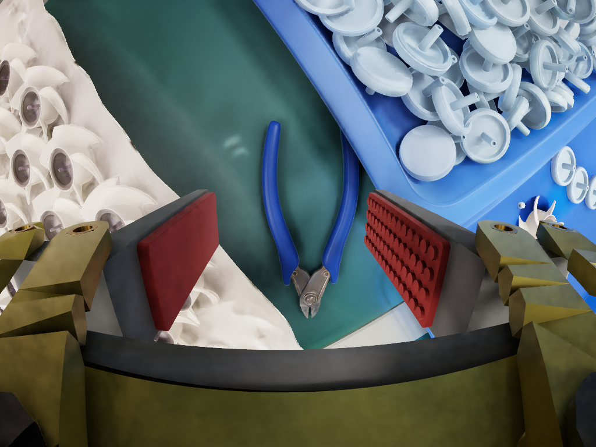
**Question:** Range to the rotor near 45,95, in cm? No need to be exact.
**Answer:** ~9 centimeters

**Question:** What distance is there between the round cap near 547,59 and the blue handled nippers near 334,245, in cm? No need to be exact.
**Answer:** ~18 centimeters

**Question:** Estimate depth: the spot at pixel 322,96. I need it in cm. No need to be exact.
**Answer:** ~12 centimeters

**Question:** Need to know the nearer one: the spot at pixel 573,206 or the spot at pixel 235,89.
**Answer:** the spot at pixel 235,89

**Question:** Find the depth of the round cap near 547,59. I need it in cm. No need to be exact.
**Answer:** ~10 centimeters

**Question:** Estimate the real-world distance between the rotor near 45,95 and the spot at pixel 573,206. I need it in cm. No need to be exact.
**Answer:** ~38 centimeters

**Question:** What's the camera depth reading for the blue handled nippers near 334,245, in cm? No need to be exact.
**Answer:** ~16 centimeters

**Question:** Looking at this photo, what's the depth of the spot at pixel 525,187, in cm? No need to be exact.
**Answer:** ~16 centimeters

